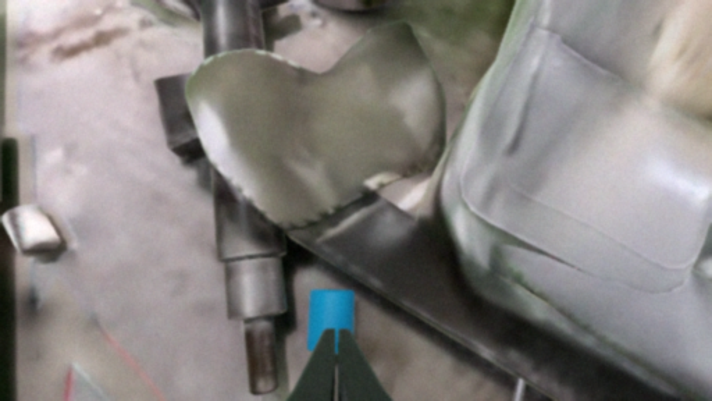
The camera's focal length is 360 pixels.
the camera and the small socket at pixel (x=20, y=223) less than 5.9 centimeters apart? Nope
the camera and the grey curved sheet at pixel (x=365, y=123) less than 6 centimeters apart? Nope
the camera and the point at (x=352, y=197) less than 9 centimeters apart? Nope
